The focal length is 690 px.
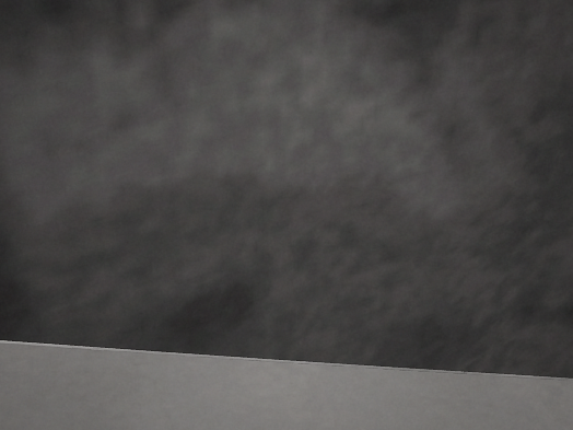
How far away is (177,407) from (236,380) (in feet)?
0.084

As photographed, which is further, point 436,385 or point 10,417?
point 436,385

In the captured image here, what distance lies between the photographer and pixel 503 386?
0.273m

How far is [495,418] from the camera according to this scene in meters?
0.260

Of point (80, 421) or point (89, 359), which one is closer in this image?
point (80, 421)

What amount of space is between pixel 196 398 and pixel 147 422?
0.020 metres

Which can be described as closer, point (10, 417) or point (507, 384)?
point (10, 417)

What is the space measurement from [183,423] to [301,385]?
0.048m

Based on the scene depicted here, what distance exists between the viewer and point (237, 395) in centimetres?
26.5

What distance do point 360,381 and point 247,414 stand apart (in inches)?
1.85

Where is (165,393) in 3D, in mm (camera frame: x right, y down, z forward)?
(-46, 68, 264)

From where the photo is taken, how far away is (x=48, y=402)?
0.259 meters

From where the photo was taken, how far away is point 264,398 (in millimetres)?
264

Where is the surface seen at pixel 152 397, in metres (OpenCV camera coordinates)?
(-0.051, 0.069, 0.262)

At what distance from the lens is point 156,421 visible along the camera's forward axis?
0.829ft

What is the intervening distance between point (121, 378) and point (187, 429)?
37mm

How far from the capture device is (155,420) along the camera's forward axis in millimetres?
253

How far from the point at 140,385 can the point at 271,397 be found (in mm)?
51

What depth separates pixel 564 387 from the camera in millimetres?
274

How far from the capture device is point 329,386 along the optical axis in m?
0.270

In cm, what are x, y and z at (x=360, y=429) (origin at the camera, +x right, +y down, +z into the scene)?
(2.7, 7.8, 25.3)
